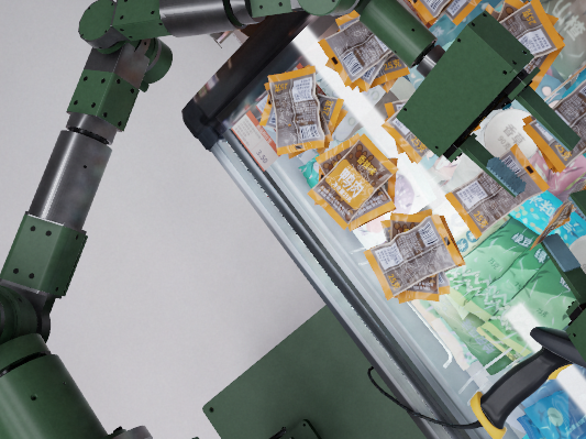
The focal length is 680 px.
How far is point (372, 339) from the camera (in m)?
0.965
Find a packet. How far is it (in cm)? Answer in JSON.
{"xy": [335, 103], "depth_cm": 95.4}
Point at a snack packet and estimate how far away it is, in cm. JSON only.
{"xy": [433, 250], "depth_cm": 89.0}
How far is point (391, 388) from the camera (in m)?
0.942
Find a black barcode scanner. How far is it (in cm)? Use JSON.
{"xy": [557, 343], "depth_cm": 81.3}
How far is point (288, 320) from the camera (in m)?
1.825
